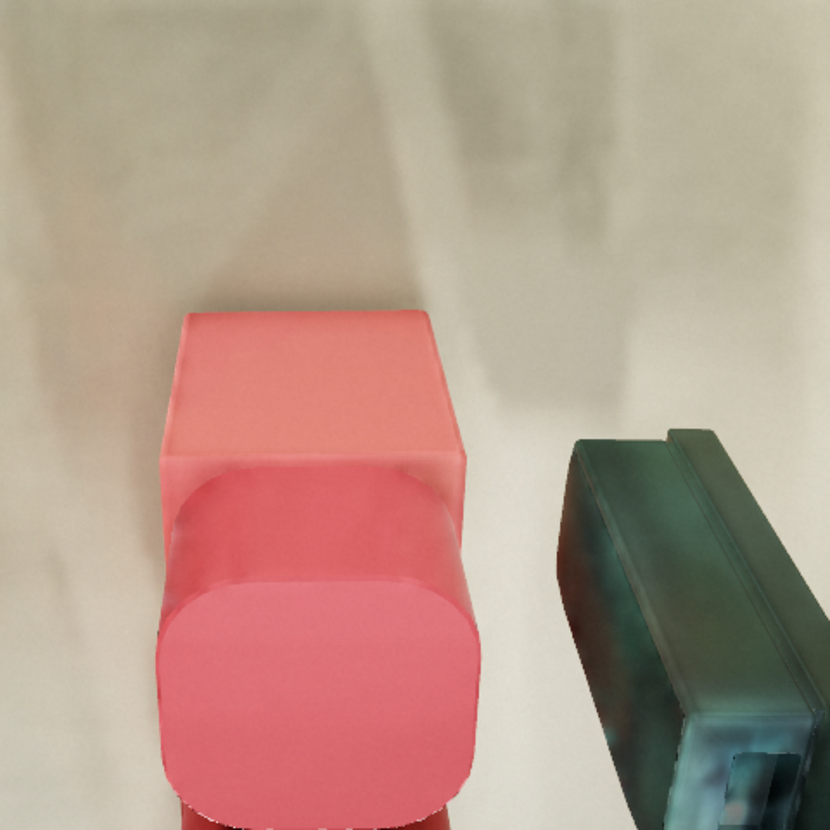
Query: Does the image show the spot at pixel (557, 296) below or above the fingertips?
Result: above
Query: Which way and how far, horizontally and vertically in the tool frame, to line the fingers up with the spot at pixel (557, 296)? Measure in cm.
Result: right by 3.7 centimetres; up by 1.5 centimetres
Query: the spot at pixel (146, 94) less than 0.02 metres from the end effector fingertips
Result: no
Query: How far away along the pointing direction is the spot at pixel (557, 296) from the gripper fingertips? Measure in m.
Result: 0.015 metres
